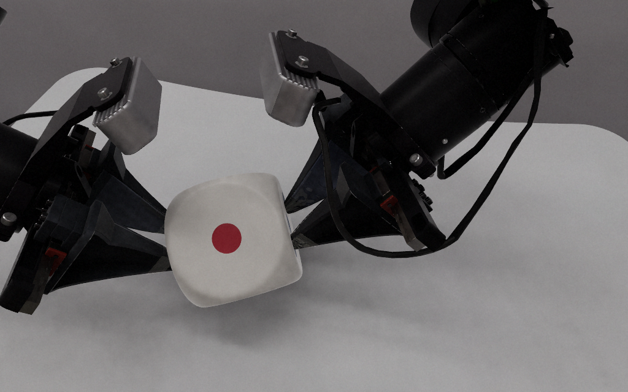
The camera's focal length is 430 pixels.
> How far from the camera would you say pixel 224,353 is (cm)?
Around 33.7 centimeters.
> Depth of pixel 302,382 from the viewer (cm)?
Around 32.2 centimeters.
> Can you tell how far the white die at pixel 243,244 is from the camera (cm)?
Around 28.2 centimeters.
